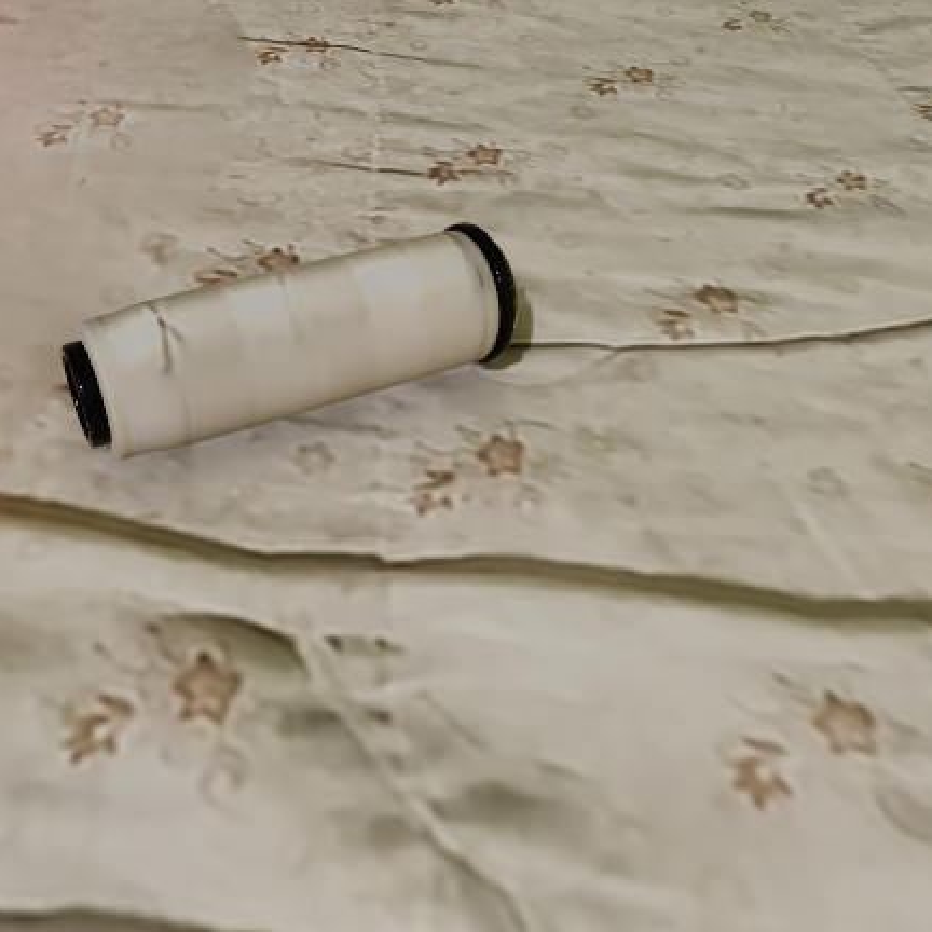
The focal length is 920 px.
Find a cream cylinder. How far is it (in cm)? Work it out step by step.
Location: (186, 385)
Edges: (71, 396), (515, 285)
Size in the image = √((515 - 71)² + (396 - 285)²) = 458 px
Real size ≈ 12.2 cm
Depth = focal length · real size / size in the image = 920 · 12.2 / 458 = 24.5 cm
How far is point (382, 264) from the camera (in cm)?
24.8
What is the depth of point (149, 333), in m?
0.226
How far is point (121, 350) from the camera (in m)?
0.223
